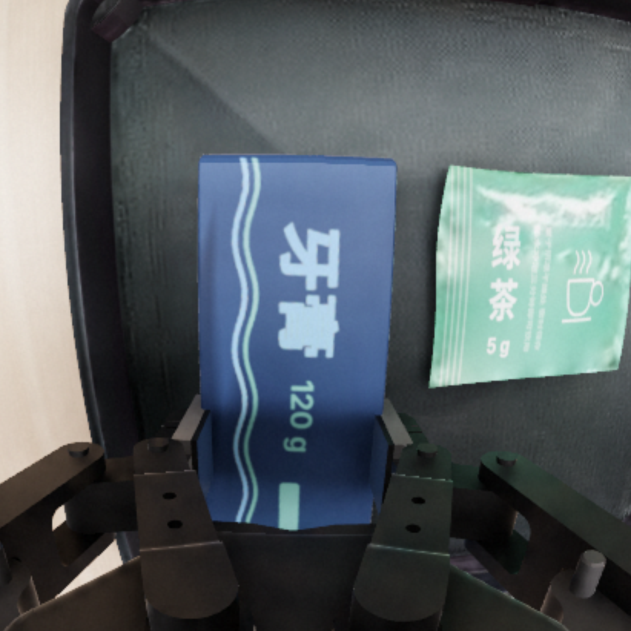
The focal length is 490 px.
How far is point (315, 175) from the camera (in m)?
0.12
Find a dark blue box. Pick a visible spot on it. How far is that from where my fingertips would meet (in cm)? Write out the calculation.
Where the fingertips would meet: pixel (291, 431), depth ~ 15.0 cm
Dark blue box: pixel (272, 215), depth ~ 12.6 cm
Ahead = object depth - fingertip depth = 12.6 - 15.0 = -2.4 cm
Right of the fingertips ~ -0.5 cm
Down from the fingertips ~ -6.2 cm
Total distance = sqrt(ahead**2 + right**2 + down**2) = sqrt((-2.4)**2 + (-0.5)**2 + (-6.2)**2) = 6.7 cm
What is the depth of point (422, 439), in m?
0.13
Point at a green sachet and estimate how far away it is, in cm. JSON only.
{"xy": [510, 274], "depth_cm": 18.2}
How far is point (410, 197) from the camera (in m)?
0.19
